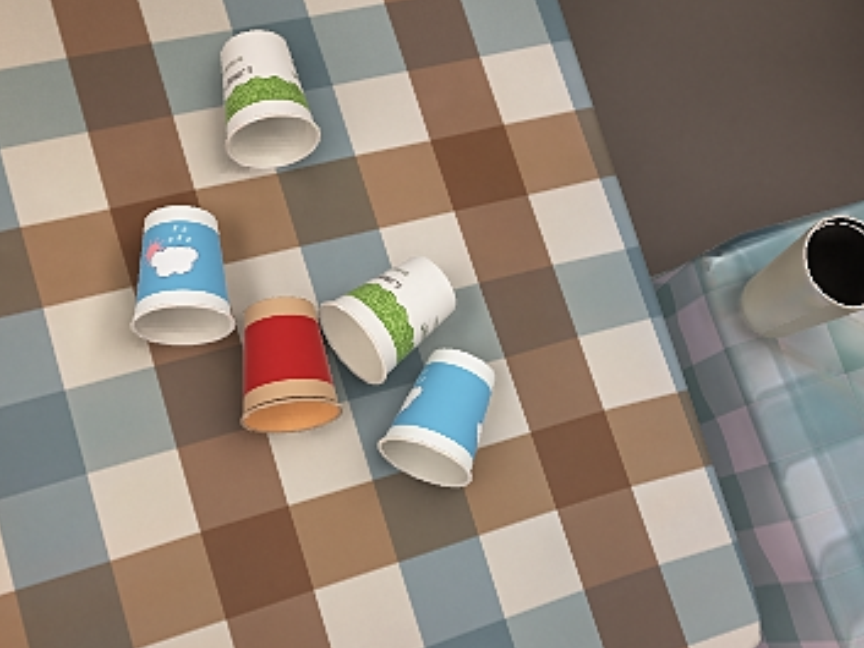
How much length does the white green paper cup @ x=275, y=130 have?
10.1 cm, roughly.
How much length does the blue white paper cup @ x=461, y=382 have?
10.1 cm, roughly.
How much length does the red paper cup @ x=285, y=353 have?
10.2 cm, roughly.
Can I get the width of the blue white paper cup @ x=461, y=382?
roughly 5.8 cm
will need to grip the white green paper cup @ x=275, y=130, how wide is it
Just about 5.9 cm.
